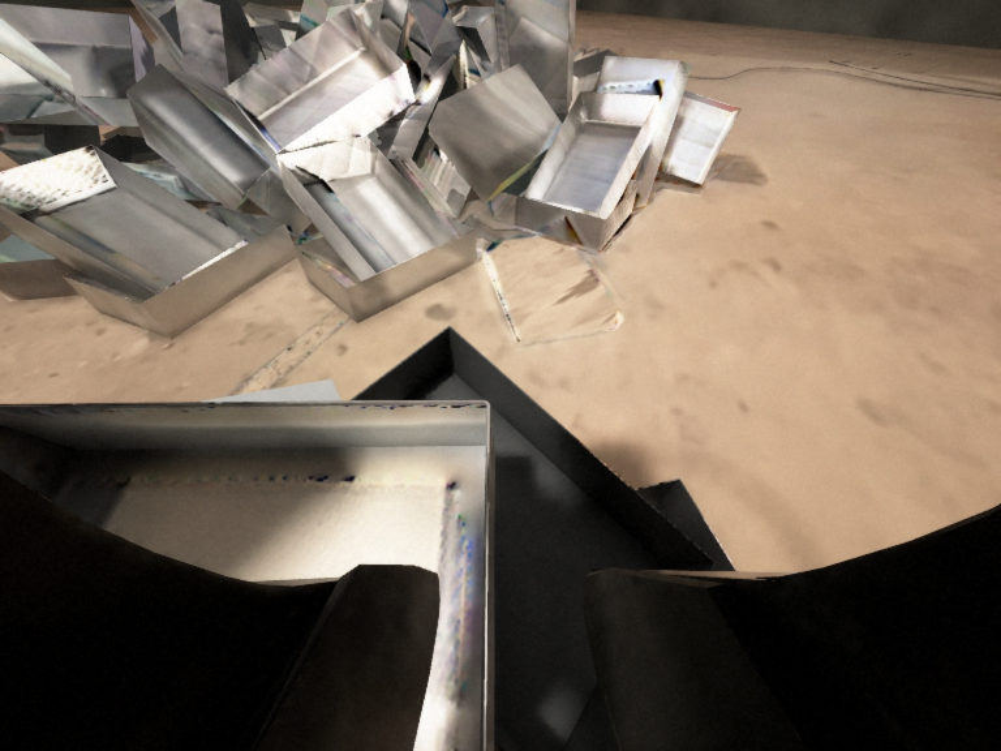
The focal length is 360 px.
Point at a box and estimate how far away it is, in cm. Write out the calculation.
Location: (351, 220)
Edges: (321, 233), (397, 171)
Size in pixels = √((397 − 321)² + (233 − 171)²) = 98 px
Actual size ≈ 13.9 cm
Depth = focal length × actual size / size in pixels = 360 × 13.9 / 98 = 51.1 cm
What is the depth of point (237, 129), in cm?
47.6
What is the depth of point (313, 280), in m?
0.47
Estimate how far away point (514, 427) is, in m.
0.26
